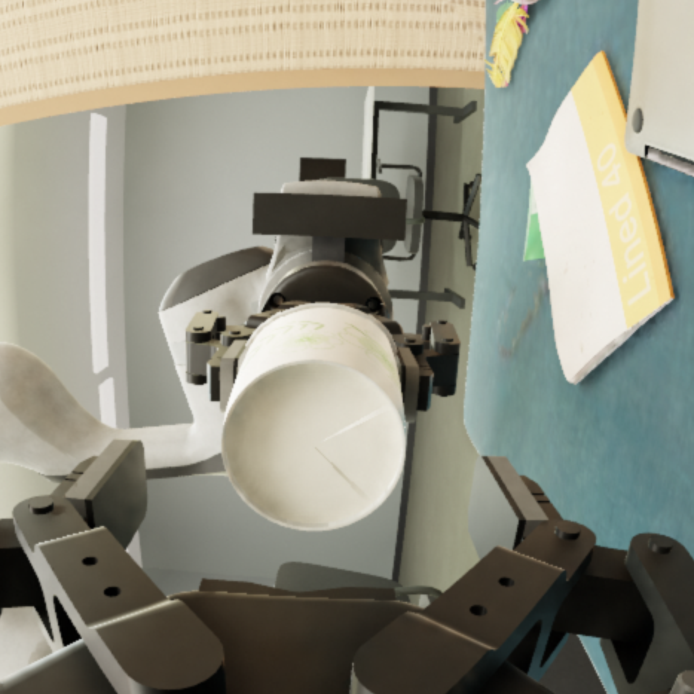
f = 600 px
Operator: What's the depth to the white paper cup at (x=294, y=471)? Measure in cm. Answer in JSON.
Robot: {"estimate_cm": 17}
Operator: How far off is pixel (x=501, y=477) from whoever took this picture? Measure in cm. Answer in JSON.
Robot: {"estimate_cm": 13}
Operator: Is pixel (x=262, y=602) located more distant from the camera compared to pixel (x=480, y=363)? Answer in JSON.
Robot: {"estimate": false}
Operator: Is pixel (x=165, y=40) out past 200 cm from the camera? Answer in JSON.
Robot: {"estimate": false}
